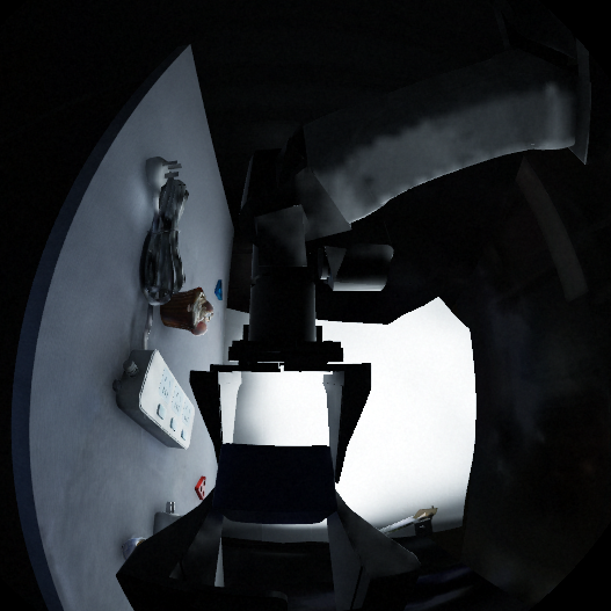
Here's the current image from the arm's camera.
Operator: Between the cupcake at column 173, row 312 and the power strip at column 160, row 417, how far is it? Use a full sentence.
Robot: The 3D distance between the power strip at column 160, row 417 and the cupcake at column 173, row 312 comes to 13.8 centimeters.
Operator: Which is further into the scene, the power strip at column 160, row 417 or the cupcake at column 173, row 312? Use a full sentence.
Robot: Looking at the power strip at column 160, row 417 and the cupcake at column 173, row 312, the one further back is the cupcake.
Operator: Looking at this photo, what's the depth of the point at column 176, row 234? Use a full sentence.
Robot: The camera sees the point at column 176, row 234 at a depth of 30.6 centimeters.
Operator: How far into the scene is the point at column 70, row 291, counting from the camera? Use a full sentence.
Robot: The distance from the camera to the point at column 70, row 291 is 15.3 centimeters.
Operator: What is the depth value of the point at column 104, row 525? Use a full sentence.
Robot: From the viewpoint of this photo, the point at column 104, row 525 is 14.3 centimeters away.
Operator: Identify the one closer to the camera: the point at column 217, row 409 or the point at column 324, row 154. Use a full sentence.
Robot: Of the point at column 324, row 154 and the point at column 217, row 409, the one nearer the lens is the point at column 324, row 154.
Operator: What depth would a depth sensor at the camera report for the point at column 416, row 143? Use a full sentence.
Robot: Relative to the camera, the point at column 416, row 143 sits at a depth of 12.5 centimeters.
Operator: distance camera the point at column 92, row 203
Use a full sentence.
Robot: The range from the camera to the point at column 92, row 203 is 17.0 centimeters.
